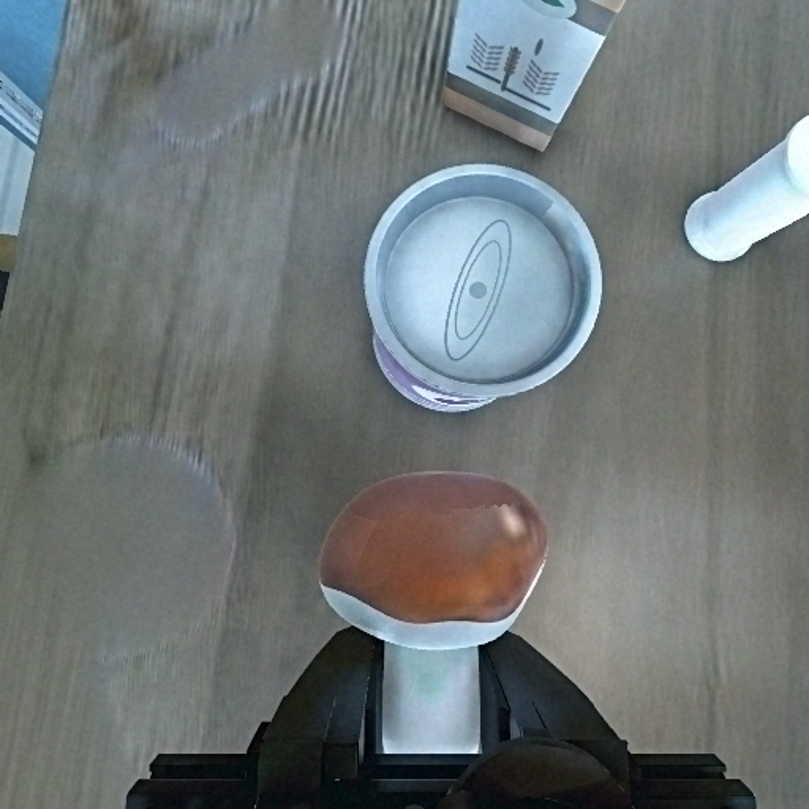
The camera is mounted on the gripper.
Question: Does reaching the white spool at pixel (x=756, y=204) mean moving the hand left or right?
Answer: right

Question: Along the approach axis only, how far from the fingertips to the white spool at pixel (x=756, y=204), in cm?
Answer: 2.4 cm

